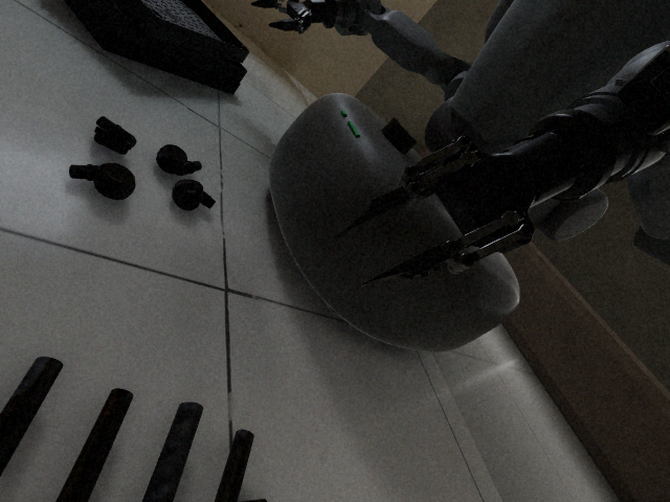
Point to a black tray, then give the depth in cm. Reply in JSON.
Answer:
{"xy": [200, 39], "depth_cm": 69.0}

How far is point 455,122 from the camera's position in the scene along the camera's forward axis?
0.605m

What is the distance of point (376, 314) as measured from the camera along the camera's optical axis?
47.5cm

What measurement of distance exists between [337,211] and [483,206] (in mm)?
251

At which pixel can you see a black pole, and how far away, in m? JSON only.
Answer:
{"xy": [232, 474], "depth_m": 0.258}

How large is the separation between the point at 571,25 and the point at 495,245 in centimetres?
42.0

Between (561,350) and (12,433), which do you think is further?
(561,350)

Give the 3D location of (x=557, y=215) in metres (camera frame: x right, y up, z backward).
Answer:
(0.513, 0.081, -0.739)

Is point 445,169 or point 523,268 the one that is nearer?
point 445,169

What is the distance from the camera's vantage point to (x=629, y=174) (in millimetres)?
251

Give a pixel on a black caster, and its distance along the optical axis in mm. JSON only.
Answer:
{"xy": [109, 186], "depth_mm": 371}

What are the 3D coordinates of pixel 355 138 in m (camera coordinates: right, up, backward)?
(0.031, 0.171, -0.488)

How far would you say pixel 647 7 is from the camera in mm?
393

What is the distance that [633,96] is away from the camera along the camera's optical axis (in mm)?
218

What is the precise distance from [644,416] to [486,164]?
1317 millimetres

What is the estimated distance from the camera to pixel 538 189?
0.744ft

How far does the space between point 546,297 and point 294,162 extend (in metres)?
1.268

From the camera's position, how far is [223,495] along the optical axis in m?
0.246

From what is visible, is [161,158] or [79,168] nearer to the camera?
[79,168]

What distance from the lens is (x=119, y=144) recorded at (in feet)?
1.387
